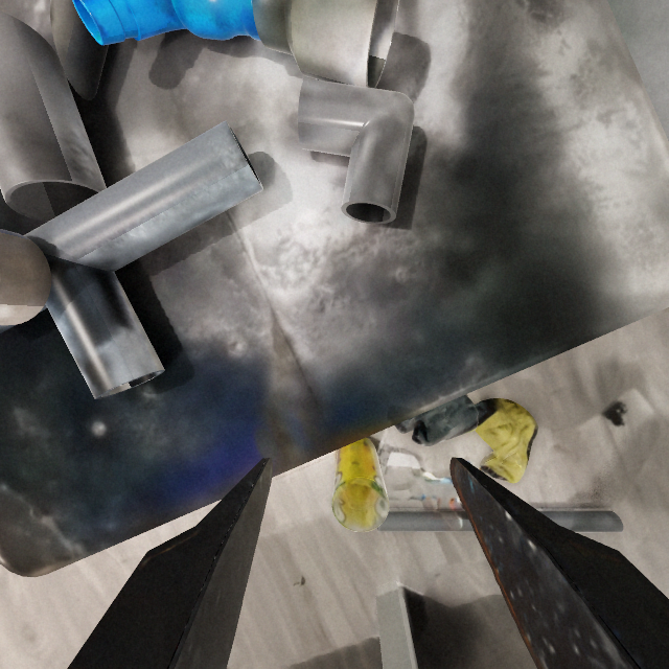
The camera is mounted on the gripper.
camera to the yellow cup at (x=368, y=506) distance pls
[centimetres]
It's roughly 34.8 centimetres from the lens.
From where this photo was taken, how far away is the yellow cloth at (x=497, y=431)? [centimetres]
About 41.3 centimetres.
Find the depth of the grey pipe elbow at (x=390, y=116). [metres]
About 0.123 metres.
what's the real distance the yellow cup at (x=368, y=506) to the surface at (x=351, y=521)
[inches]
They're about 1.2 inches apart.
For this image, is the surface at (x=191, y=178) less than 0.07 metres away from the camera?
No.
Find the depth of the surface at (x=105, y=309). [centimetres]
Roughly 13.5 centimetres.
